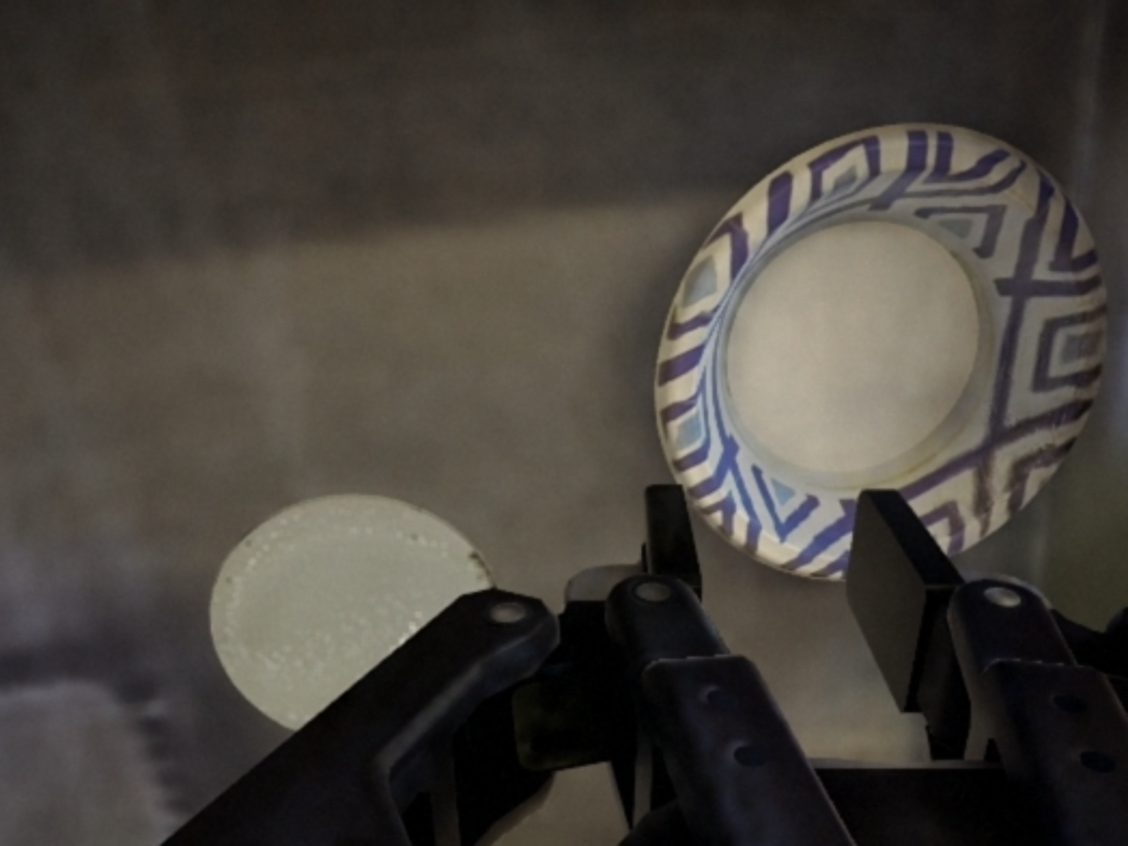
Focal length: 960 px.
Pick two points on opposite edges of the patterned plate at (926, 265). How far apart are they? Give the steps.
Physical span ~ 15.1 cm
Opposite edges: (709, 525), (1054, 179)
Span in pixels = sqrt((1054 - 709)**2 + (525 - 179)**2) = 489 px
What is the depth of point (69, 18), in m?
0.281
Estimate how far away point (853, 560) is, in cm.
16.9
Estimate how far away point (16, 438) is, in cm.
33.2
